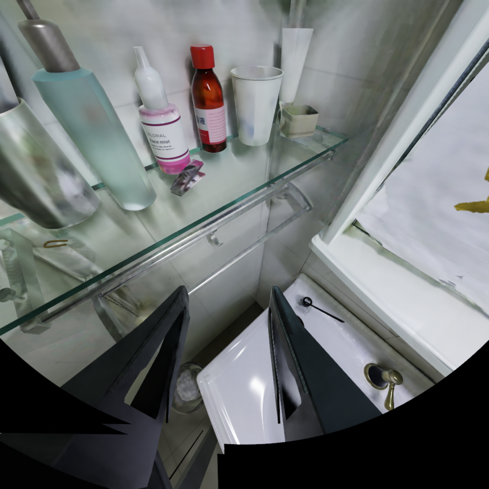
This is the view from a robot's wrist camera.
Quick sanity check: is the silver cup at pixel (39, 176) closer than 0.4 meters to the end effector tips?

Yep.

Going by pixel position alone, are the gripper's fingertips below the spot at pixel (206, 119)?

Yep.

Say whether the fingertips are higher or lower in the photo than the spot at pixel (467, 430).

Higher.

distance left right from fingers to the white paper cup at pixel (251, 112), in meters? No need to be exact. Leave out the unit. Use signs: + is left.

-0.02

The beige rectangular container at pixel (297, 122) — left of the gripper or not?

Nope.

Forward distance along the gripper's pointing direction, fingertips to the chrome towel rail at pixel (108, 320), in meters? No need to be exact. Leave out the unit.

0.07

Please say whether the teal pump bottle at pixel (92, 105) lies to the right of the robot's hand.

Nope.

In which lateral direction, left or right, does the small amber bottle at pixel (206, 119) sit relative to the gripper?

left

